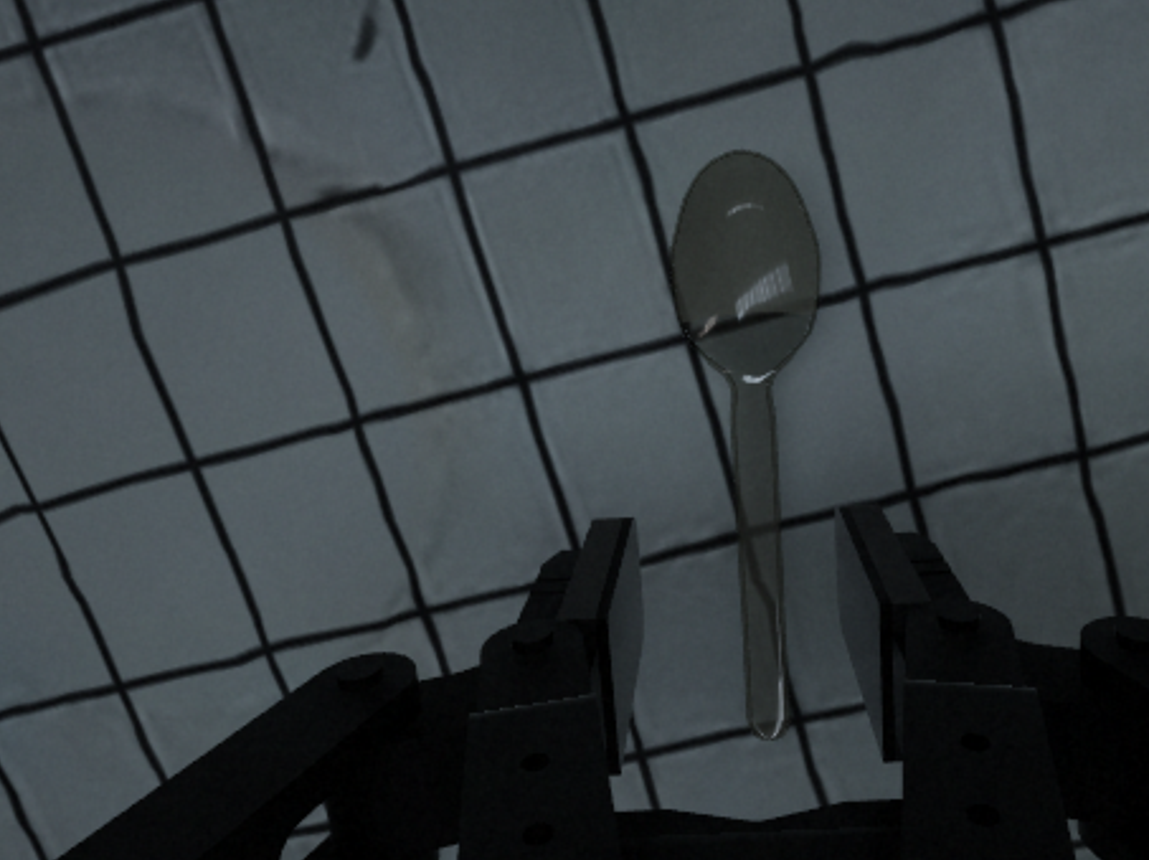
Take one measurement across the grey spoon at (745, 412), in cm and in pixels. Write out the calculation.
True span: about 11.5 cm
Edge pixels: (745, 149), (745, 674)
Span in the image = 674 - 149 = 525 px
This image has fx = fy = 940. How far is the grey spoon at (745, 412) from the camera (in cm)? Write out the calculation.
Depth = focal length * true span / span in the image = 940 * 11.5 / 525 = 20.6 cm
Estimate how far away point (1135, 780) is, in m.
0.100
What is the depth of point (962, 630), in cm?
10.7
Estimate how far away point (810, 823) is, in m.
0.081
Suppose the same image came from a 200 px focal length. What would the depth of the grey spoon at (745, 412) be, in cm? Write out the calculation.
Depth = focal length * true span / span in the image = 200 * 11.5 / 525 = 4.4 cm
